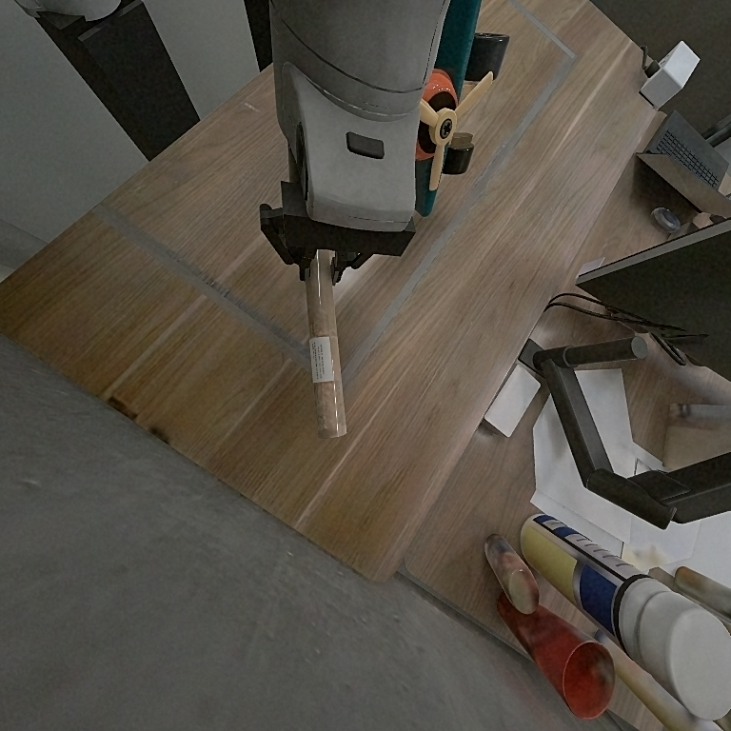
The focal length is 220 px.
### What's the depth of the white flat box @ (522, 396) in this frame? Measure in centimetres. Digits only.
42.8

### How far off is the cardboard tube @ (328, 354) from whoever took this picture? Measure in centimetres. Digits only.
28.1

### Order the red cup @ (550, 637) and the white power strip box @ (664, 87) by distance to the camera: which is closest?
red cup

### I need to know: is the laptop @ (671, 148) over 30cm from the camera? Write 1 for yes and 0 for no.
1

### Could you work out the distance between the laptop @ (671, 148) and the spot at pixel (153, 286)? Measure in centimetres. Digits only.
131.6

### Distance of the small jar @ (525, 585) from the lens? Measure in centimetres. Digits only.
34.0

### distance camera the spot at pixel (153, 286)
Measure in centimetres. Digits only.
34.5

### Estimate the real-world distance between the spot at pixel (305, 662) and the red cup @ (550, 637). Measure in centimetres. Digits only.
37.1

